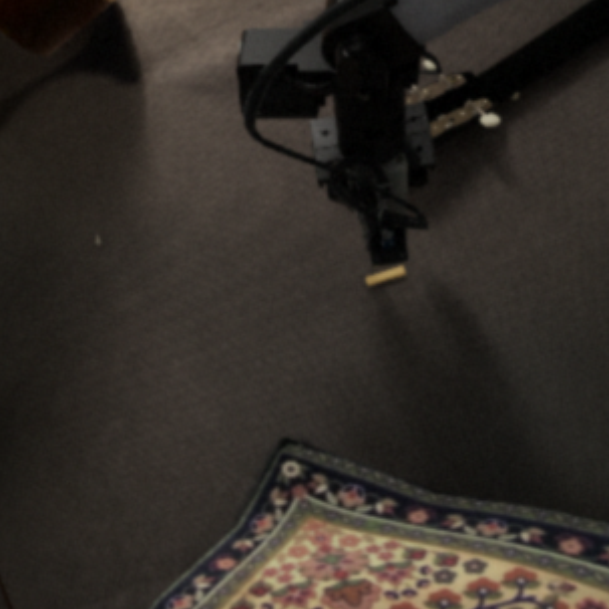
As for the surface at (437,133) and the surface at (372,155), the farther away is the surface at (437,133).
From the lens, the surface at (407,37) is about 28 inches away.
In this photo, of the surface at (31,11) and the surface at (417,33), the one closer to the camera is the surface at (417,33).
